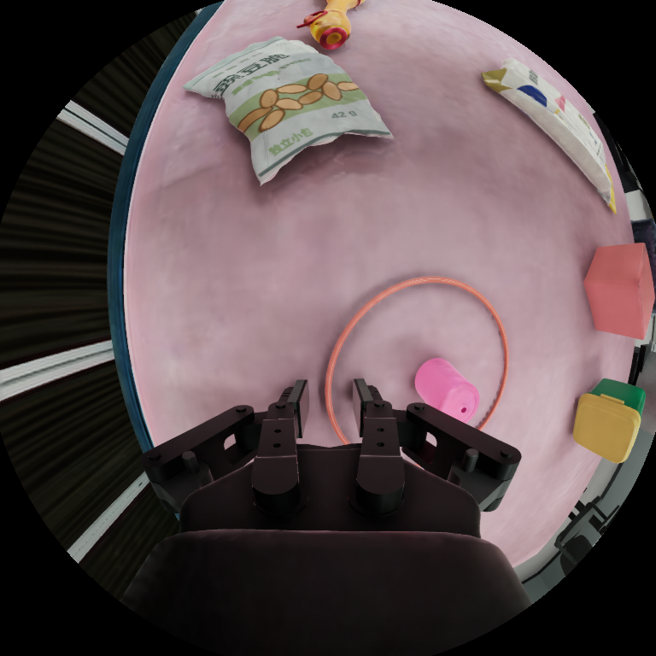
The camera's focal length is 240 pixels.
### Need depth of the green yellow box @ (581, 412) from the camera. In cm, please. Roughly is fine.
14 cm from the camera.

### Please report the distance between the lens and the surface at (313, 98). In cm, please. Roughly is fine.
It's 10 cm away.

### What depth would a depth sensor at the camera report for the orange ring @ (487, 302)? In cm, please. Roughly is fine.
14 cm.

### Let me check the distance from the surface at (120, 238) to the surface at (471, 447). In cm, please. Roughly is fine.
roughly 28 cm

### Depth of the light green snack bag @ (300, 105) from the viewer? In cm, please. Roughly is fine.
It's roughly 10 cm from the lens.

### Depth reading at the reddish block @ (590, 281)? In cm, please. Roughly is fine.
13 cm or so.

